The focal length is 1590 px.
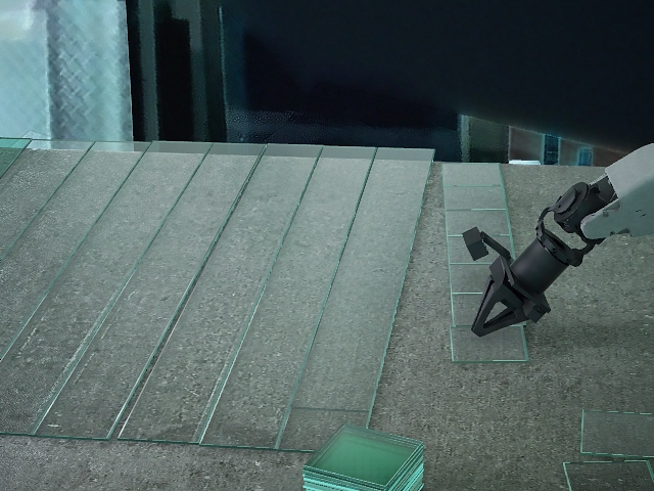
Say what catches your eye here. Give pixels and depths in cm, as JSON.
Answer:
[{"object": "stacked glass squares", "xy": [379, 451], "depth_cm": 177.6}, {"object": "long clear glass strip", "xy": [346, 328], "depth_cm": 217.2}]

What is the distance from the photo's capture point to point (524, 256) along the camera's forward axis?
6.853ft

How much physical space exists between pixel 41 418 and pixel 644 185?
2.660 feet

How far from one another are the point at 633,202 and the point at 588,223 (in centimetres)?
6.3

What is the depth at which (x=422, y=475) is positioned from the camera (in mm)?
1813

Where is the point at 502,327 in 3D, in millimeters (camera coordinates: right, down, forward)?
(235, 110, 2129)

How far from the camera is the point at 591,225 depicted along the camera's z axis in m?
2.033

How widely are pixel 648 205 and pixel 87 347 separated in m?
0.765

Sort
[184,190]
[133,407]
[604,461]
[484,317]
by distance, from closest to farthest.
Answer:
[604,461] < [133,407] < [484,317] < [184,190]

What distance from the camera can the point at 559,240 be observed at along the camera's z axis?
6.922 feet

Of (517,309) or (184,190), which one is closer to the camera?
(517,309)

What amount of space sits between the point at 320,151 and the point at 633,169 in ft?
2.763

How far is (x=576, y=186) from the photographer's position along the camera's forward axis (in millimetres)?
2077

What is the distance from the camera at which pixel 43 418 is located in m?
1.974

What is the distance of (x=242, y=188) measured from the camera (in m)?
2.637

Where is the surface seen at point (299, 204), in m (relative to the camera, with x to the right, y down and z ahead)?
(-0.044, -0.067, 2.572)

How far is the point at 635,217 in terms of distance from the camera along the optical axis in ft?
6.660

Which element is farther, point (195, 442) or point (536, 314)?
point (536, 314)
